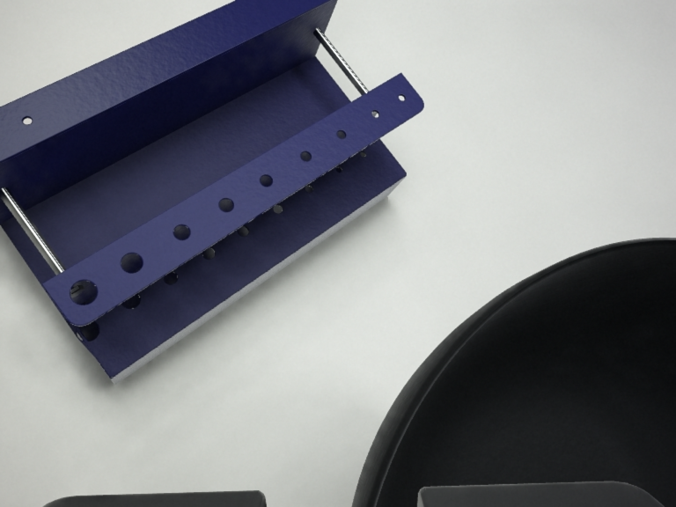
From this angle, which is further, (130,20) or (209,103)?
(130,20)

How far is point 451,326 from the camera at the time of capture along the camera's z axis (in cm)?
35.2

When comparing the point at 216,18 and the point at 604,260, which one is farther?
the point at 216,18

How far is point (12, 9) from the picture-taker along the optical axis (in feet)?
1.09

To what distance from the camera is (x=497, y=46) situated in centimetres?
42.5

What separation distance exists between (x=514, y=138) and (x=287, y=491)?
266 mm

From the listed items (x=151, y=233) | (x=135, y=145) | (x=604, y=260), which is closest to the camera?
(x=604, y=260)

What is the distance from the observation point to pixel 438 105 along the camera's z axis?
39.5cm

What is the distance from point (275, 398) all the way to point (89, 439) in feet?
0.30

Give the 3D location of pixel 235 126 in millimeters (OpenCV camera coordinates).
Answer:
(-54, -67, 315)

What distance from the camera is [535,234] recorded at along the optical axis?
15.23 inches

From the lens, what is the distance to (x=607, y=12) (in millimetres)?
466

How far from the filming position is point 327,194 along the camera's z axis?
1.045ft

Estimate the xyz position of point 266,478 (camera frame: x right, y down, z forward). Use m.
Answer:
(-0.036, 0.112, 0.299)

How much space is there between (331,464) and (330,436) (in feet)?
0.05

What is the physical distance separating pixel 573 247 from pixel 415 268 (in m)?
0.11

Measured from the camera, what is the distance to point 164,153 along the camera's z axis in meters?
0.30

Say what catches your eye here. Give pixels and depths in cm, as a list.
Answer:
- blue block (262, 113): 32.2 cm
